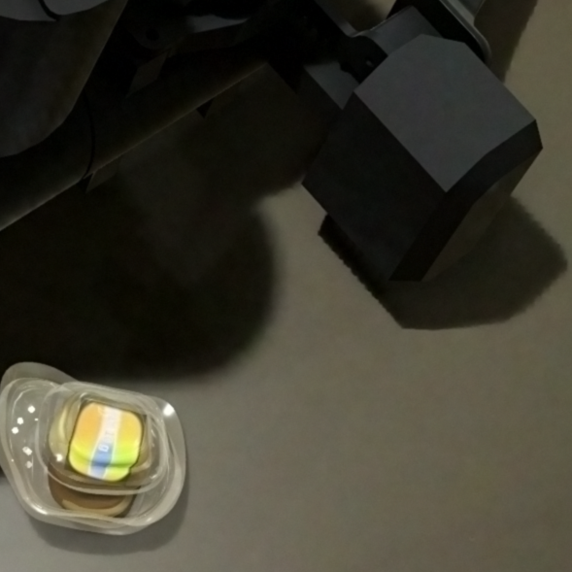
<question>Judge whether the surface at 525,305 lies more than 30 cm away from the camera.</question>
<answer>Yes</answer>
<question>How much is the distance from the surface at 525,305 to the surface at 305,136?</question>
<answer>Approx. 7 cm</answer>
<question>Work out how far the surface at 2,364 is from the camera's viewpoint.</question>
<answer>Approx. 64 cm</answer>
